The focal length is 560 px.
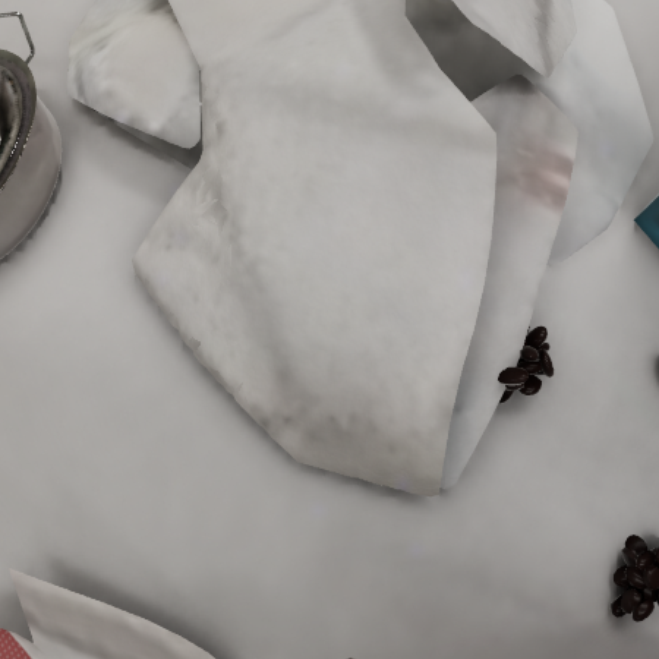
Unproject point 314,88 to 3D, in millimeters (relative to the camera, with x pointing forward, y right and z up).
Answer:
(162, -5, 74)

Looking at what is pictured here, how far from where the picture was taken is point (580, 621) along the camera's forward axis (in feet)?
0.555

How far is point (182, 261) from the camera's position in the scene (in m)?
0.189

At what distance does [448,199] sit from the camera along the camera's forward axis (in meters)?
0.156

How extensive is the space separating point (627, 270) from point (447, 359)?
9.8 centimetres

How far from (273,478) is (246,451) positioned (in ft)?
0.042

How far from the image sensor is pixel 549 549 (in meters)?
0.176

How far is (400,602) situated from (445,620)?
18 millimetres

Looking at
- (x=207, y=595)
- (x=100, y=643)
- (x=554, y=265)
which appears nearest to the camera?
(x=100, y=643)

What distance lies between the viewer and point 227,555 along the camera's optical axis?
0.180 m

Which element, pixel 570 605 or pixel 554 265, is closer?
pixel 570 605

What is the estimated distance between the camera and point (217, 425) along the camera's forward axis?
19.1 cm

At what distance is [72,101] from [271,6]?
0.108 metres

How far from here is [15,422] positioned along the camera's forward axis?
194 millimetres

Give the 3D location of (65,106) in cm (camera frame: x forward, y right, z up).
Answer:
(22.7, -12.2, 10.4)

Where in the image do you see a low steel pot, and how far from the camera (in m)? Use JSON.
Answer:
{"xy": [28, 185], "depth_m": 0.193}

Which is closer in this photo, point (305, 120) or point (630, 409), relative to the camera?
point (305, 120)

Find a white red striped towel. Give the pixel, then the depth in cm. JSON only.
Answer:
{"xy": [330, 81], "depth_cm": 16.2}

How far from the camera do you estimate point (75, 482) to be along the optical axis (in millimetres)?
188
